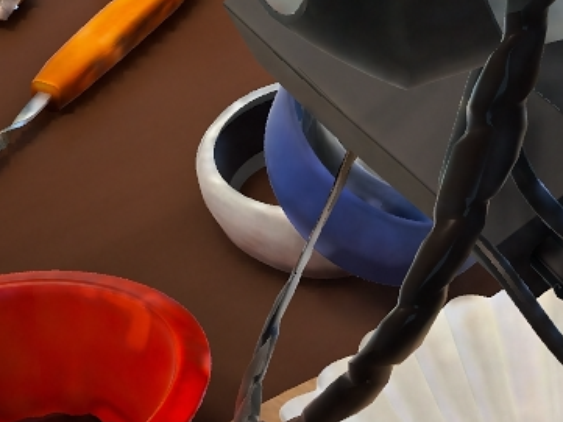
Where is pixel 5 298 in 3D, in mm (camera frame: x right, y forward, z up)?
(-95, 1189, -30)

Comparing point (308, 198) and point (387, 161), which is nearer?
point (387, 161)

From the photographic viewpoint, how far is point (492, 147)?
0.654 metres

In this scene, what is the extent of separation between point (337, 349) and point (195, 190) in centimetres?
11.6

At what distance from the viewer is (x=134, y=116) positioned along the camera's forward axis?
53.26 inches

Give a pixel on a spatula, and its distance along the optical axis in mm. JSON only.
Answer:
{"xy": [156, 0], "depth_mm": 1392}

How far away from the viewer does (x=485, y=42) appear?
2.298 ft

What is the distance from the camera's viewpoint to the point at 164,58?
4.542ft

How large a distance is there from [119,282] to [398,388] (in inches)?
4.10

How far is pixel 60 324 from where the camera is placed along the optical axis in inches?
46.76

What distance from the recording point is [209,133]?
128.7 cm

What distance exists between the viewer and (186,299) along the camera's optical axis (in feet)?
4.111

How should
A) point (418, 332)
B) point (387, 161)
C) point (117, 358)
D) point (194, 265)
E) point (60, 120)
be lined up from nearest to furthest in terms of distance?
point (418, 332) → point (387, 161) → point (117, 358) → point (194, 265) → point (60, 120)

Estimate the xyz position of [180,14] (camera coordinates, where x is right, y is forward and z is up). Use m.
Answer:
(-0.041, 1.410, 0.080)

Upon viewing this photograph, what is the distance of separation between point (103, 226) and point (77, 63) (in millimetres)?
92

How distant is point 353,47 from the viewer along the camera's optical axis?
70.2cm

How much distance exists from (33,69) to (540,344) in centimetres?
30.6

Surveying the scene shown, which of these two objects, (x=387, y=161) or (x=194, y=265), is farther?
(x=194, y=265)
